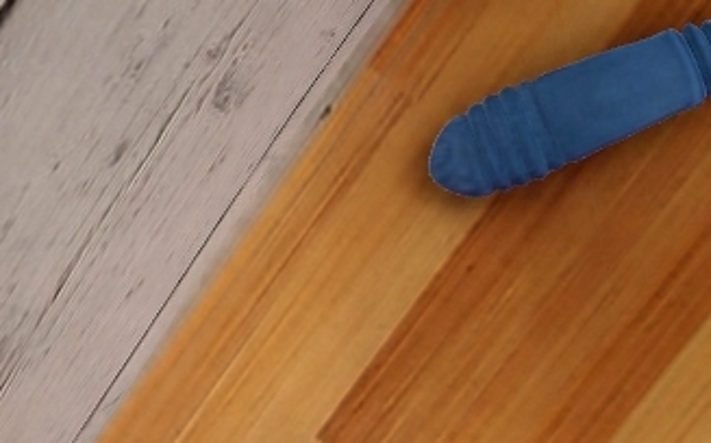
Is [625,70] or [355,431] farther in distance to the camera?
[355,431]

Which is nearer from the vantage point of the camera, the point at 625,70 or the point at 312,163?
the point at 625,70

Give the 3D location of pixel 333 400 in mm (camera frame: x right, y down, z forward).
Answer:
(-5, 48, 214)

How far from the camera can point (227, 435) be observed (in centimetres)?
22.2

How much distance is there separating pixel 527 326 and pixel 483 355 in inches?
0.53

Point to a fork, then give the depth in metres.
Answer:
(505, 131), 0.186 metres

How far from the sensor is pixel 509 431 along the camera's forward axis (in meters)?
0.201

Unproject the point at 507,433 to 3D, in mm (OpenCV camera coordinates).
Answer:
(39, 55, 201)

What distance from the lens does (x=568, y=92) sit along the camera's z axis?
17.9cm

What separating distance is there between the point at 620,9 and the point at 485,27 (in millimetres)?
34

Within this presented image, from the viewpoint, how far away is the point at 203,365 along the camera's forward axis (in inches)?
8.80

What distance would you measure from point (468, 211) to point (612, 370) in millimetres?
54

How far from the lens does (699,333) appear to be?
0.188 meters

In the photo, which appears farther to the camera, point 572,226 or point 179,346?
point 179,346

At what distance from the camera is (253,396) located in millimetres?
220

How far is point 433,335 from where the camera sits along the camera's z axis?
8.10 inches

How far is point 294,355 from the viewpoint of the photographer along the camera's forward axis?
216mm

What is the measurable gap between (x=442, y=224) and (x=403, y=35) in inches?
2.02
